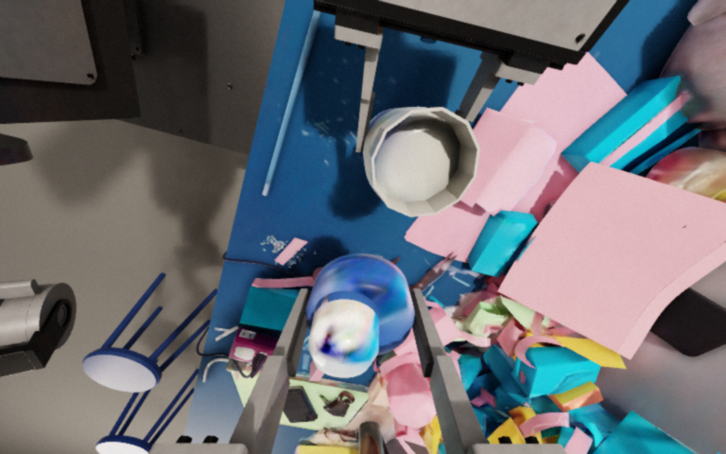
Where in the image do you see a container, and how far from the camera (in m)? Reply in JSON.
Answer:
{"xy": [417, 167], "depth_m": 0.131}

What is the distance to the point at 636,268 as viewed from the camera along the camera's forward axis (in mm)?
283

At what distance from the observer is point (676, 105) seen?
0.25 metres

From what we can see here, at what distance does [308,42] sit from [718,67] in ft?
1.33

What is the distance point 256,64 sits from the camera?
543 millimetres

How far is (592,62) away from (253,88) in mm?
640

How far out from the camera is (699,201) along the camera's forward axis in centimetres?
24.2

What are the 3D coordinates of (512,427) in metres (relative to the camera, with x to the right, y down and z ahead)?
(0.199, 0.266, 0.299)

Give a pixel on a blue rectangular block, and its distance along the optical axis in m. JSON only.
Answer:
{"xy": [649, 130], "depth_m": 0.256}

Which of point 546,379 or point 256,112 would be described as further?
point 256,112

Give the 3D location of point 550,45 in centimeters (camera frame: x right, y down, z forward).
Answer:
(10.1, -9.8, 12.1)

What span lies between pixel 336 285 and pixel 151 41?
0.78 meters

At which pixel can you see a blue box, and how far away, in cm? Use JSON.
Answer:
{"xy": [261, 302], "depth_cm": 36.6}

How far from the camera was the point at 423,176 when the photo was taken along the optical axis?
134 millimetres

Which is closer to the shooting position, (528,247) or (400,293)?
(400,293)

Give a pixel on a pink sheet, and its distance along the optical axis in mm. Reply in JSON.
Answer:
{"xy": [581, 275], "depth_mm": 307}

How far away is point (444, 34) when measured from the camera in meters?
0.13

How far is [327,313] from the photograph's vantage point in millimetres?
101

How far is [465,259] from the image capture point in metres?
0.38

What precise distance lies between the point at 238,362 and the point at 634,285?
0.68m

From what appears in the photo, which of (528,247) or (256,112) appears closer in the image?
(528,247)
